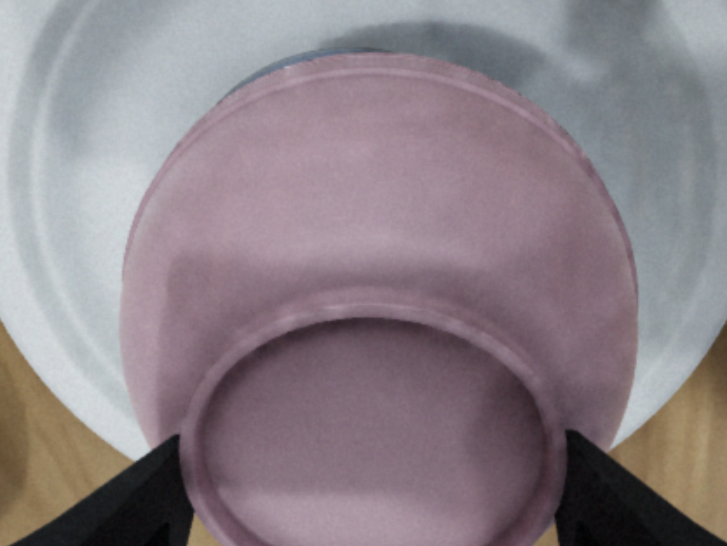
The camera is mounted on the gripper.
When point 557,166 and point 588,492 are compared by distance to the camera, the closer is point 588,492.
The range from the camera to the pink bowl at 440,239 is 97mm.
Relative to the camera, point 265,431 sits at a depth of 109mm.
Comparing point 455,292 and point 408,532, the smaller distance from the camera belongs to point 455,292.
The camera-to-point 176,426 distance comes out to 112mm.
